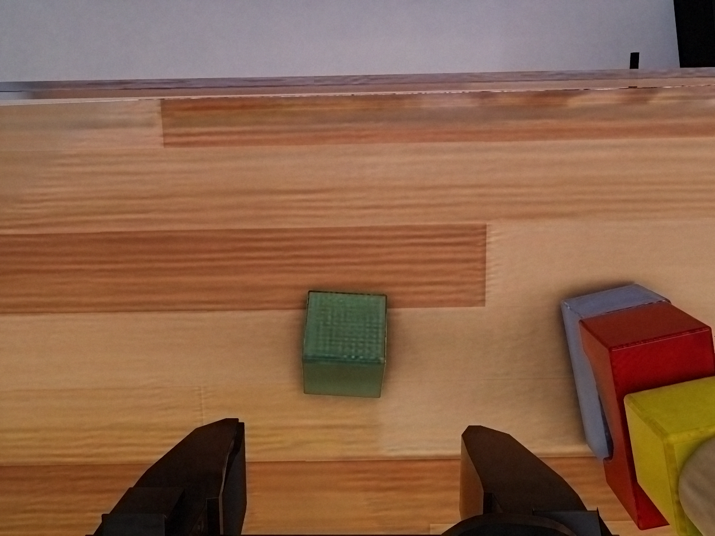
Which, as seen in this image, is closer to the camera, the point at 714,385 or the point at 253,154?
the point at 714,385

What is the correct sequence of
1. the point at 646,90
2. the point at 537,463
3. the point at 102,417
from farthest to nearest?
the point at 102,417 > the point at 646,90 > the point at 537,463

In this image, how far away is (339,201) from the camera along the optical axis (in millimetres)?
242

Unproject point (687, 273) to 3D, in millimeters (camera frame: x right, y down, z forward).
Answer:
(121, 2, 246)

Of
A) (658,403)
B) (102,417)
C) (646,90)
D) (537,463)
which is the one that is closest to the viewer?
(537,463)

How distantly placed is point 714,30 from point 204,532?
725mm

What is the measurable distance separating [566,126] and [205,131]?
127 millimetres

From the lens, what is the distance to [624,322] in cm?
20.7

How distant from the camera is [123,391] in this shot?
10.08 inches

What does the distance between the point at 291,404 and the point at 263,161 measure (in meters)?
0.092

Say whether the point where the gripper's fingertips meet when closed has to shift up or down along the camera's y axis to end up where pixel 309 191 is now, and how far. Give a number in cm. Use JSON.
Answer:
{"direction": "up", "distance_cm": 7.4}

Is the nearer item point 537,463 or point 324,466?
point 537,463

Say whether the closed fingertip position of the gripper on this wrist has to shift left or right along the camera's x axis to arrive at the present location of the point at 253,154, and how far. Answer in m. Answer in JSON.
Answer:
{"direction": "left", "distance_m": 0.036}

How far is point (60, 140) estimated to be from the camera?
0.782 ft

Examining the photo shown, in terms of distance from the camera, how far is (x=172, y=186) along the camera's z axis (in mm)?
241

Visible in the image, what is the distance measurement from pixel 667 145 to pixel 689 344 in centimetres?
8.2

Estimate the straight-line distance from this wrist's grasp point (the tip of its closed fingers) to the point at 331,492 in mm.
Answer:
109

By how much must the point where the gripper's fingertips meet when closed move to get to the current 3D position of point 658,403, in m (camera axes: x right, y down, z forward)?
(0.083, -0.010, 0.019)

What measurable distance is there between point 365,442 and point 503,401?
55mm

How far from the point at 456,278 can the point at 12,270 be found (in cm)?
16.4

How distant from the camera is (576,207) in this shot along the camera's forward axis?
24.2 centimetres

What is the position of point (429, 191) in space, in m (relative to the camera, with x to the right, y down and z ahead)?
(0.026, -0.027, 0.241)

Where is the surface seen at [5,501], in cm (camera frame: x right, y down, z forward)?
(-13.9, 9.2, 26.5)

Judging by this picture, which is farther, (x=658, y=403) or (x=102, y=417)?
(x=102, y=417)

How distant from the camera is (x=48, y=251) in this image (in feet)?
0.807

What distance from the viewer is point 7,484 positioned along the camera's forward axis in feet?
0.865

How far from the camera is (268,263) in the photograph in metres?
0.246
